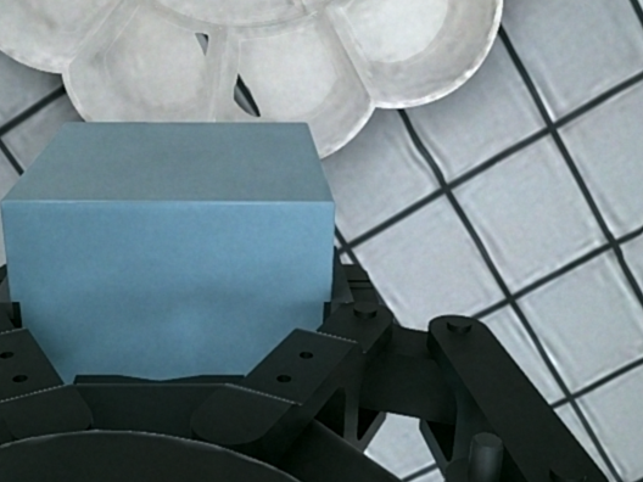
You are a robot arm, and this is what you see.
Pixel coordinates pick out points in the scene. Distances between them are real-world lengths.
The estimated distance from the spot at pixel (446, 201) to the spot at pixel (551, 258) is 4.3 centimeters.
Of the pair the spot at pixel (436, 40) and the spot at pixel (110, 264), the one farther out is the spot at pixel (436, 40).
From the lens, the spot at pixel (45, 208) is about 16.5 centimeters away.
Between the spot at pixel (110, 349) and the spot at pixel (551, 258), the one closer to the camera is the spot at pixel (110, 349).
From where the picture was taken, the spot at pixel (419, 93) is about 25.3 centimeters away.
